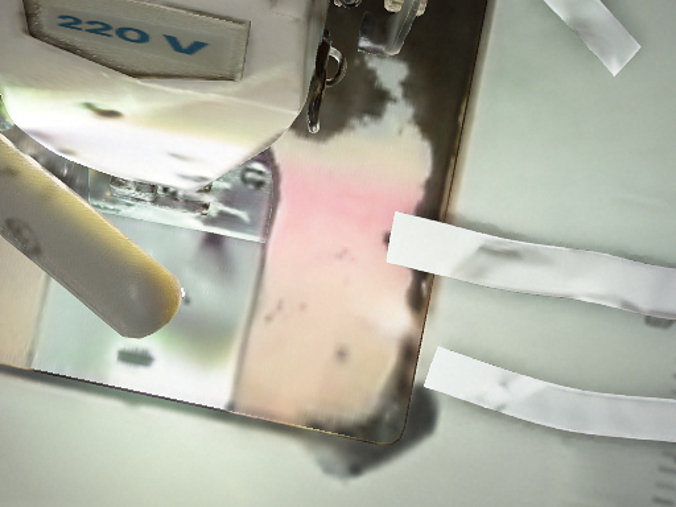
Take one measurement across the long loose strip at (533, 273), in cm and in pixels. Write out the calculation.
Real span ≈ 1.6 cm
Edge pixels: (529, 294), (539, 244)
Span in pixels = √((539 - 529)² + (294 - 244)²) = 51 px
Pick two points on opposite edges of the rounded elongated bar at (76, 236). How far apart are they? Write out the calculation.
Real span ≈ 2.1 cm
Edge pixels: (47, 273), (98, 211)
Span in pixels = √((98 - 47)² + (273 - 211)²) = 80 px
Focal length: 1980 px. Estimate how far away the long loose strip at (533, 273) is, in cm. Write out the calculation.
Distance from the camera = focal length · real span / span in pixels = 1980 · 1.6 / 51 = 62.1 cm
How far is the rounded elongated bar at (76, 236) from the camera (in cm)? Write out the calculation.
Distance from the camera = focal length · real span / span in pixels = 1980 · 2.1 / 80 = 52.0 cm
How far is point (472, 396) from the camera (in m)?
0.611
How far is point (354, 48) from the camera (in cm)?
64.6
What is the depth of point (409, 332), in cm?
62.4
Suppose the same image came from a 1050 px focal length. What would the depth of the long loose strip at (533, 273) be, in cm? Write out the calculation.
Distance from the camera = focal length · real span / span in pixels = 1050 · 1.6 / 51 = 32.9 cm
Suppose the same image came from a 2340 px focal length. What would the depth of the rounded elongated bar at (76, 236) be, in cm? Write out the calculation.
Distance from the camera = focal length · real span / span in pixels = 2340 · 2.1 / 80 = 61.4 cm
